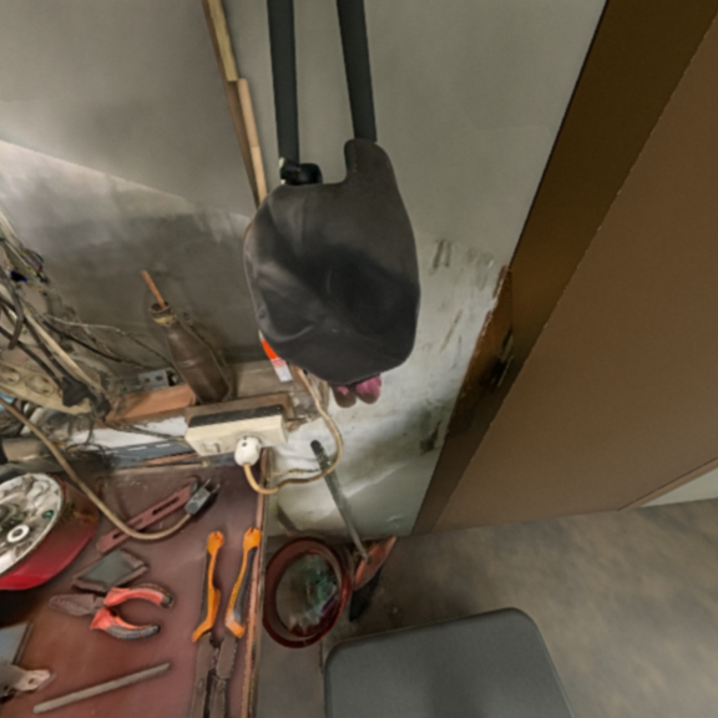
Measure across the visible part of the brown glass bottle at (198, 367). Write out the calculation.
Real span ≈ 17.7 cm
Edges: (152, 304), (223, 401)
Span in the image = sqrt((223 - 152)^2 + (401 - 304)^2) = 120 px
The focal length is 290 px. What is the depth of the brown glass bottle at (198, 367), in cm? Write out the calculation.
Depth = focal length * real span / span in the image = 290 * 17.7 / 120 = 42.8 cm
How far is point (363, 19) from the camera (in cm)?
15.0
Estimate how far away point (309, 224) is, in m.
0.193
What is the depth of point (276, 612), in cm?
90.7
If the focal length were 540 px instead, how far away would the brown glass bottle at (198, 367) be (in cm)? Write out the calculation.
Depth = focal length * real span / span in the image = 540 * 17.7 / 120 = 79.7 cm
